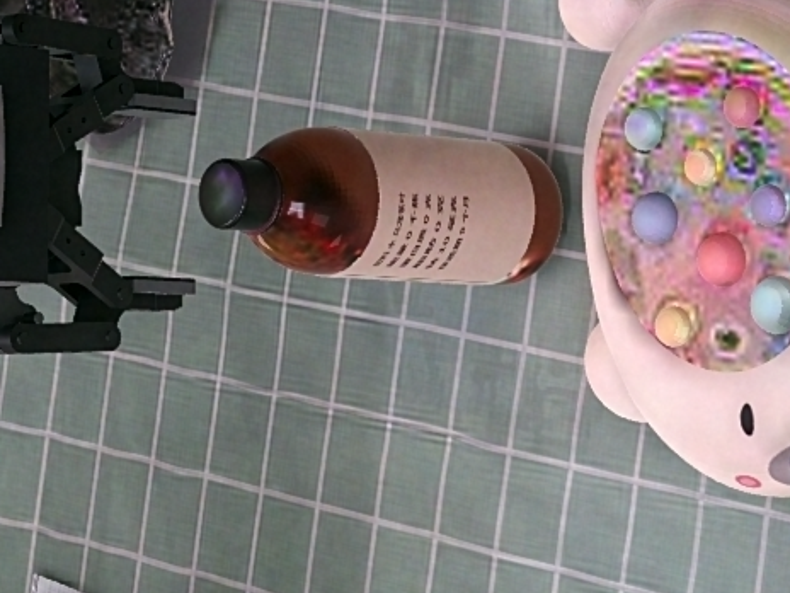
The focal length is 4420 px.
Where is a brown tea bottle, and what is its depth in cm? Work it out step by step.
Location: (354, 188)
Edges: (400, 281), (412, 134)
Span in the image = sqrt((412 - 400)^2 + (281 - 134)^2) = 147 px
Real span: about 6.5 cm
Distance = focal length * real span / span in the image = 4420 * 6.5 / 147 = 195.4 cm
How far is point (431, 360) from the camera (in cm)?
205.3
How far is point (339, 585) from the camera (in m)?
2.086
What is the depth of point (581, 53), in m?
2.001
